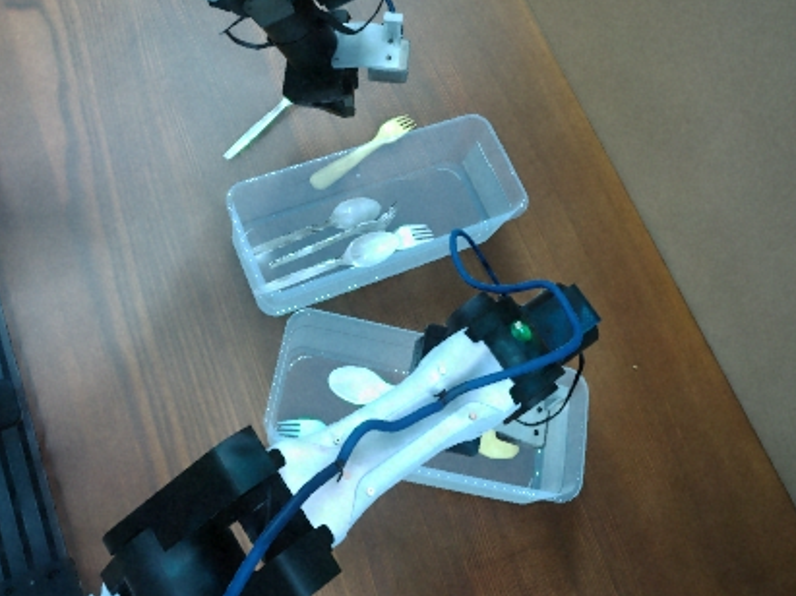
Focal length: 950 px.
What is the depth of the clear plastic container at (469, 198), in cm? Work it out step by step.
Real size ≈ 14.8 cm
Edges: (354, 147), (399, 272)
Size in the image = sqrt((399 - 354)^2 + (272 - 147)^2) = 133 px
Distance from the camera = focal length * real size / size in the image = 950 * 14.8 / 133 = 105.7 cm
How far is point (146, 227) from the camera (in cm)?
104.2
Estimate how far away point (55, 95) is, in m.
1.084
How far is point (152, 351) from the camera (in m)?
0.984
